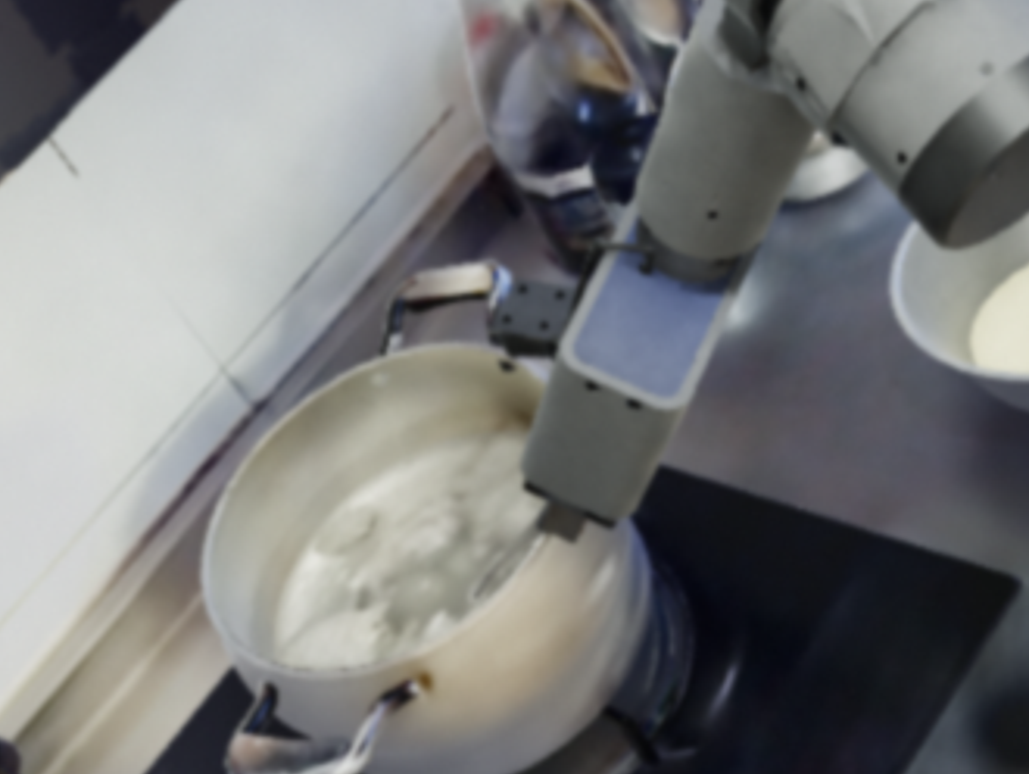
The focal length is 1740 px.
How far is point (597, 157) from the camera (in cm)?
106.9
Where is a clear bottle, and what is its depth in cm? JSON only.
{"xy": [565, 57], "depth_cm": 105.9}
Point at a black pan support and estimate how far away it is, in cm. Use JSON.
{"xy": [634, 734], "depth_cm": 85.9}
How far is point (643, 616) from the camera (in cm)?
87.9
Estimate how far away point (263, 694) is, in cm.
82.4
